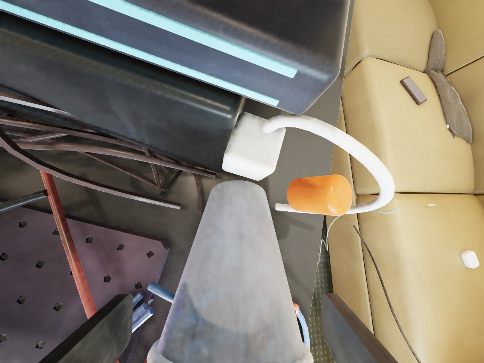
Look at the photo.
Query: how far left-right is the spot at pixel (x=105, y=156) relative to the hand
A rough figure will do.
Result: 0.13 m to the left, roughly.
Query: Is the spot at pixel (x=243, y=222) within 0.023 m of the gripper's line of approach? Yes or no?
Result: No.
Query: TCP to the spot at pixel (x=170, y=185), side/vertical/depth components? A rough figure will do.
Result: 0.07 m to the left, 0.06 m up and 0.08 m forward to get there.
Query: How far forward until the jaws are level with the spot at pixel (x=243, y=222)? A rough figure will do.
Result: Still 0.02 m.
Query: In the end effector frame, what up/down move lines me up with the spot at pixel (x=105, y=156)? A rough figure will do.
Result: Roughly 0.09 m up.
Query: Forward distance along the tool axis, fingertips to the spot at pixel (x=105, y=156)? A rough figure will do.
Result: Roughly 0.07 m ahead of the tips.
